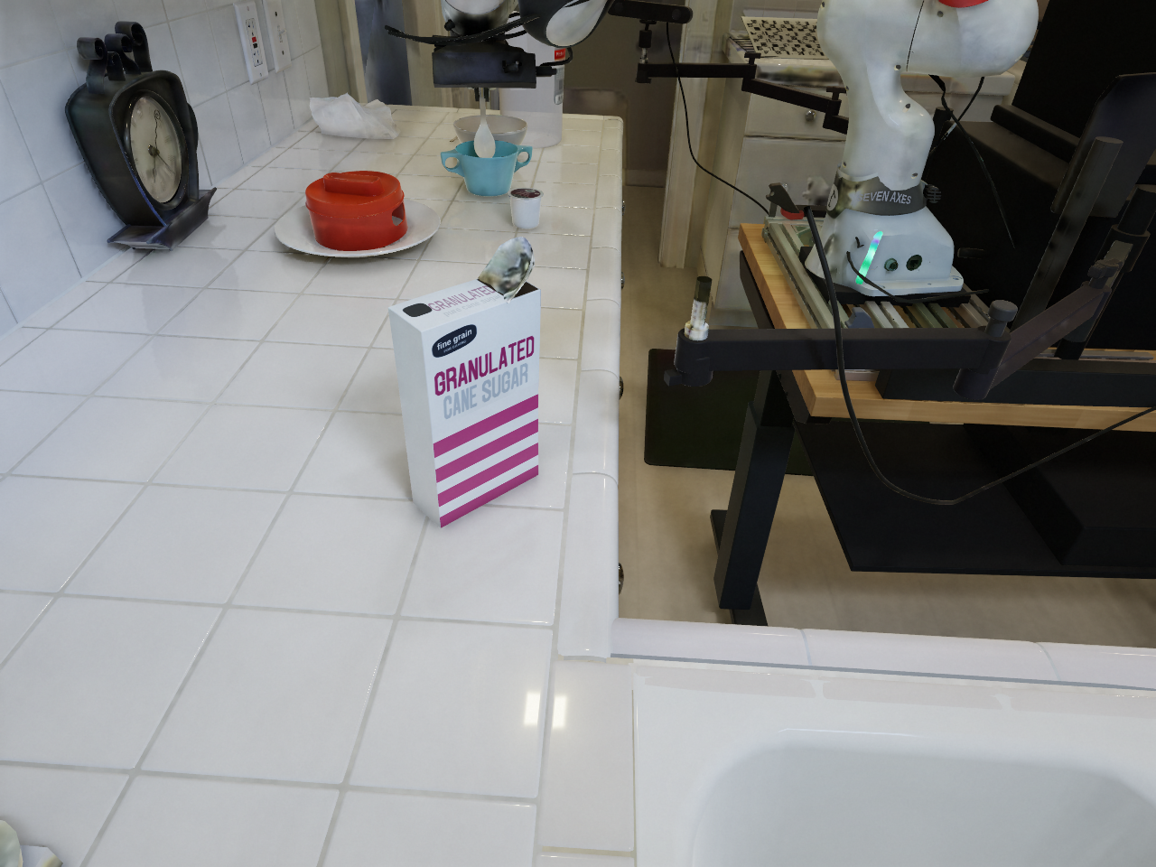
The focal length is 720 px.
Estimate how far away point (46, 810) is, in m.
0.365
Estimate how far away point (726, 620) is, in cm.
164.3
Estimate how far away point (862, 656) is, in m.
0.460
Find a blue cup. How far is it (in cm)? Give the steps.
Position in the image: (479, 169)
Endpoints: (445, 168), (519, 168)
Apparent size = 519 - 445 = 74 px
Actual size ≈ 11.6 cm
Distance from the camera = focal length × actual size / apparent size = 720 × 11.6 / 74 = 112.9 cm
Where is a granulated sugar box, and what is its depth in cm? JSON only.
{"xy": [439, 339], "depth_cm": 44.7}
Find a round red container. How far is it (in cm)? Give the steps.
Position in the image: (354, 193)
Endpoints: (309, 214), (404, 207)
Apparent size = √((404 - 309)² + (214 - 207)²) = 95 px
Actual size ≈ 12.8 cm
Distance from the camera = focal length × actual size / apparent size = 720 × 12.8 / 95 = 97.0 cm
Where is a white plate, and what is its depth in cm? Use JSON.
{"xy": [424, 217], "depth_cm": 98.3}
